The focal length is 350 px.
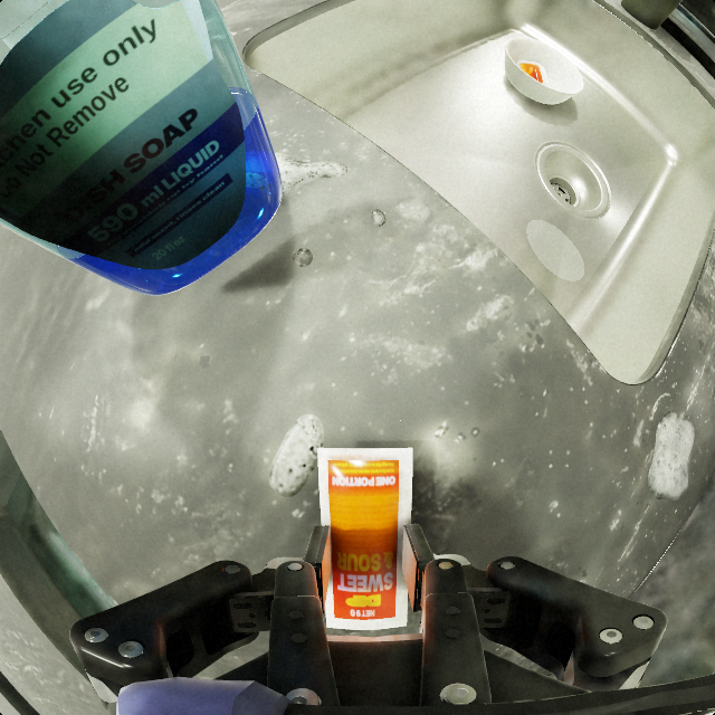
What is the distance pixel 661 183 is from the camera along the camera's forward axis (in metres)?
0.33

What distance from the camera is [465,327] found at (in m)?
0.17

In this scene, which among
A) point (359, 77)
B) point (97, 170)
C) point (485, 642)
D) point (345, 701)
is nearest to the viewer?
point (345, 701)

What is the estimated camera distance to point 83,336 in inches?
6.63

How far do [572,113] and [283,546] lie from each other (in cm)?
59.6

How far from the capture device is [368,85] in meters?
0.33

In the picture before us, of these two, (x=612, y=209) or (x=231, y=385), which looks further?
(x=612, y=209)

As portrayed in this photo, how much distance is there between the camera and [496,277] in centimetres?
17.0

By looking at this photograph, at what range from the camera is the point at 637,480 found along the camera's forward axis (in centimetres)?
15.9

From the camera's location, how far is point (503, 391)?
6.49 inches

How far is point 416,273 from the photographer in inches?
6.70

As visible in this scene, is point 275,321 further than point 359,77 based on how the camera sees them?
No

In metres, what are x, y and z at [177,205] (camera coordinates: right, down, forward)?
(-0.068, -0.058, 0.110)

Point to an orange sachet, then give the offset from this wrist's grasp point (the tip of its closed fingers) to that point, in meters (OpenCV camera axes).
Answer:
[363, 482], offset (-0.001, -0.032, -0.004)

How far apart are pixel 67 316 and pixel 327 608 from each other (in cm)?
22.9

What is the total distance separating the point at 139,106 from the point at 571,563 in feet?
0.94

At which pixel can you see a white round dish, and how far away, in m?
[563, 75], 0.319 m

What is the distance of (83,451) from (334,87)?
0.42 m

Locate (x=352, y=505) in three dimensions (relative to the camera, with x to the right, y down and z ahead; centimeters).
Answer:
(-0.2, 5.9, 13.0)
